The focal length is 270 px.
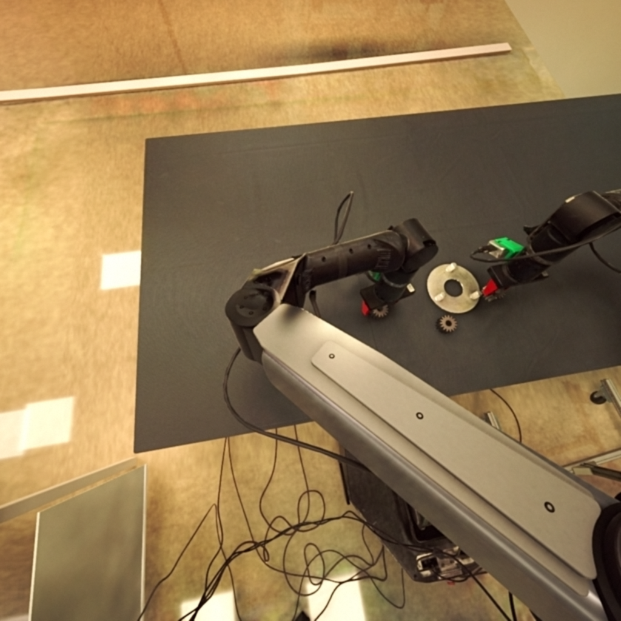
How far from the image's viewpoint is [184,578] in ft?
3.951

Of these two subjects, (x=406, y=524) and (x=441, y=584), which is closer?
(x=406, y=524)

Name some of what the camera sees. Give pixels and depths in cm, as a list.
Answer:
- silver carrier (467, 300): 68.3 cm

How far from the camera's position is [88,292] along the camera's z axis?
5.238 ft

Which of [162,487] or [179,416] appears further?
[162,487]

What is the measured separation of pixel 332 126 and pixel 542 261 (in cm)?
72.4

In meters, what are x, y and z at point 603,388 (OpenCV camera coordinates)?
(1.585, 0.421, 1.433)

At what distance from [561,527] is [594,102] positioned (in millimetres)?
1440

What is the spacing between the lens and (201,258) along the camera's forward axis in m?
0.703

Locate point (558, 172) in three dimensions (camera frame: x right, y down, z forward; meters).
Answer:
(0.780, -0.434, 0.833)

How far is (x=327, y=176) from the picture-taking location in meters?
0.798

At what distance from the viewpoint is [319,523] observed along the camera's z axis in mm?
1218

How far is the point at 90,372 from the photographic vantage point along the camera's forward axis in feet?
4.786

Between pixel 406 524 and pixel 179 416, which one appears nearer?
pixel 179 416

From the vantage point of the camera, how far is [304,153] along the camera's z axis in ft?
2.696

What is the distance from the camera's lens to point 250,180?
0.784 metres

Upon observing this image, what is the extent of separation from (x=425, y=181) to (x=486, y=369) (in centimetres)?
56.5

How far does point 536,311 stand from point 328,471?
3.819 feet
